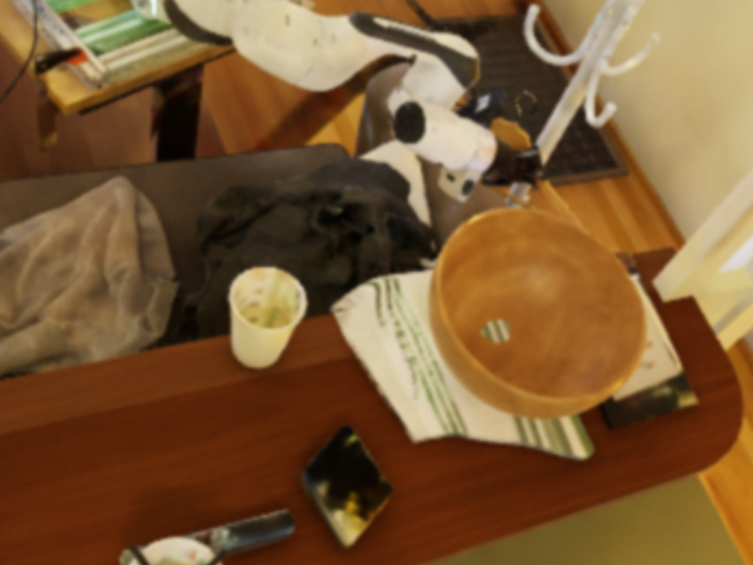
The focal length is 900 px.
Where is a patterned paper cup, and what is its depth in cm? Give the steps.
Location: (259, 303)
Opposite edges: (267, 267), (267, 365)
Size in the image = 365 - 267 = 98 px
Actual size ~ 12.0 cm
Depth = focal length * actual size / size in the image = 900 * 12.0 / 98 = 110.2 cm
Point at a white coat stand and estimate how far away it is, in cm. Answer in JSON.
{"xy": [578, 88], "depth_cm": 174.4}
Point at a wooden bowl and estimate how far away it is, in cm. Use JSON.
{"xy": [576, 353], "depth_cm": 119.8}
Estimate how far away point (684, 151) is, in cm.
286.0
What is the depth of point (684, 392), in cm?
125.1
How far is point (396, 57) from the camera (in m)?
2.991
